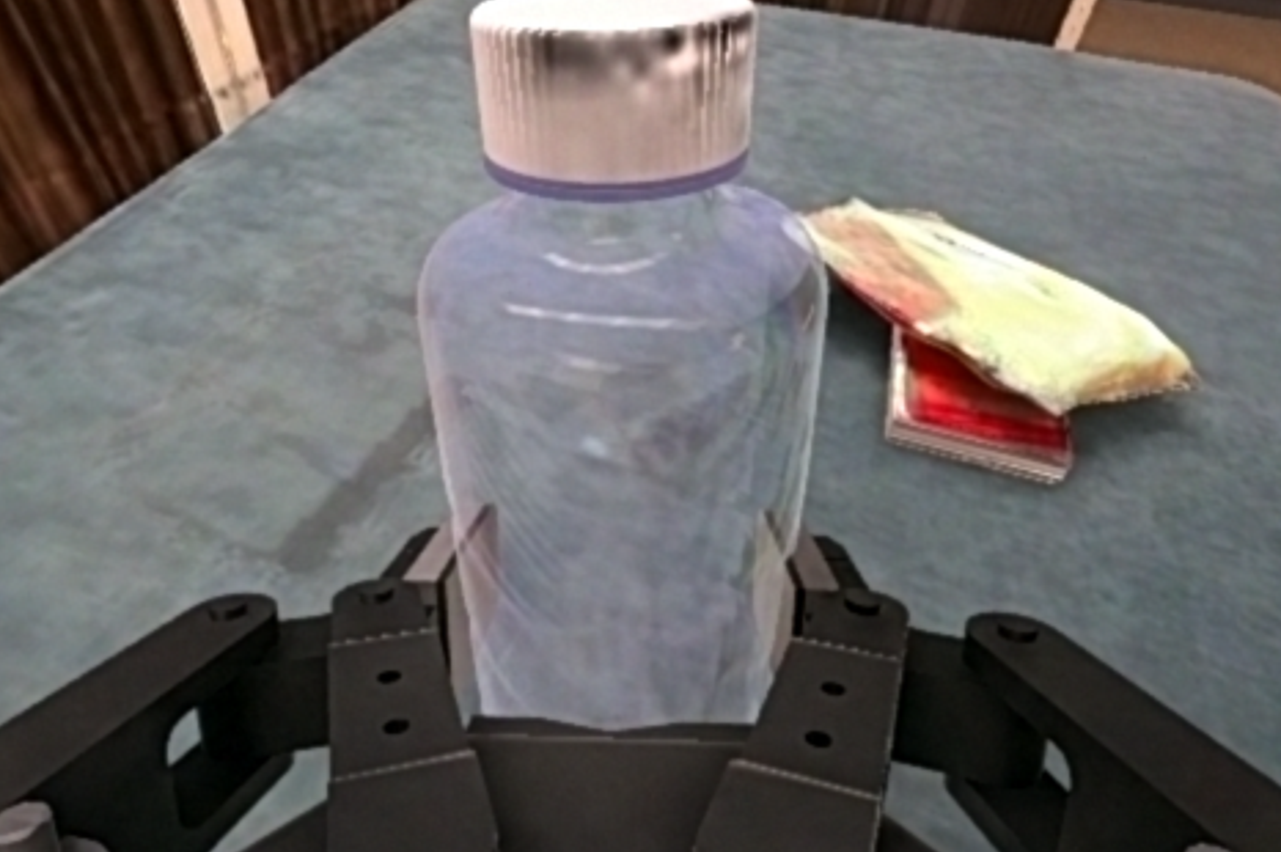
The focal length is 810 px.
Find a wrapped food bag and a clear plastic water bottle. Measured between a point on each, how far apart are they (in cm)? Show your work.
Wrapped food bag: at (1001, 303), depth: about 35.0 cm
Clear plastic water bottle: at (655, 468), depth: about 9.1 cm
Gap in the image plane: about 17.8 cm
Depth gap = 35.0 - 9.1 = 25.9 cm
Straight-line distance = sqrt(gap in the image plane^2 + depth gap^2) = sqrt(17.8^2 + 25.9^2) = 31.4 cm
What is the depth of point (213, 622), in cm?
10.5
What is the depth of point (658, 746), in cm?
8.3
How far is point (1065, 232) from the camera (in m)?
0.479
